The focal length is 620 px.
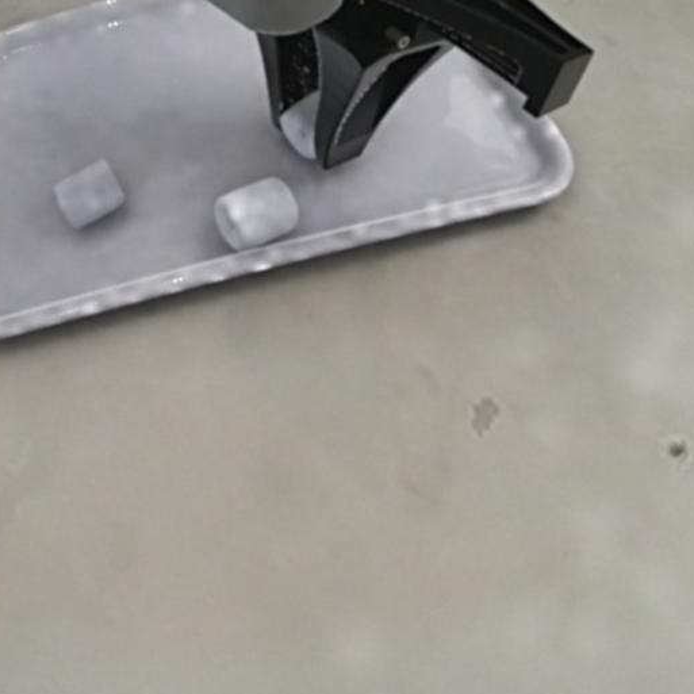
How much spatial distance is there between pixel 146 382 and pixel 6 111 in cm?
16.2

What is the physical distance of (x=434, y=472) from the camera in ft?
0.633

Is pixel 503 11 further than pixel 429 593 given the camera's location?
No

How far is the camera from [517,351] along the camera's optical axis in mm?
212

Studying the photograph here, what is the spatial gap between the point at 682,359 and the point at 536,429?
2.77 inches

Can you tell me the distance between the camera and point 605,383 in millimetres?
209

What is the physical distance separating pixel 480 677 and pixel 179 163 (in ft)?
0.710

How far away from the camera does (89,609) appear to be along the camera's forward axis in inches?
6.58

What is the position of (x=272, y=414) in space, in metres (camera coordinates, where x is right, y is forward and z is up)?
(-0.024, 0.198, -0.022)

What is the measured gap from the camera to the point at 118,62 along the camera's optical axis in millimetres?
262

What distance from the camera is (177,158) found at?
23.7cm

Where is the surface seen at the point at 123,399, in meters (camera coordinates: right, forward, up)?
(-0.074, 0.197, -0.018)

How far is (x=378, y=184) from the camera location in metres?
0.235

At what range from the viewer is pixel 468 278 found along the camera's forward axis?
0.734 feet

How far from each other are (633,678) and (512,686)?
4.2cm

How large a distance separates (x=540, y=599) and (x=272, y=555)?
8.4 centimetres

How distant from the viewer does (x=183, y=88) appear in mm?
254

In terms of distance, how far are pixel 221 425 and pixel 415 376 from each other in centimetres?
6.6

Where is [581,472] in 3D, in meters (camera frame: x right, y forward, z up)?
(0.079, 0.195, -0.042)
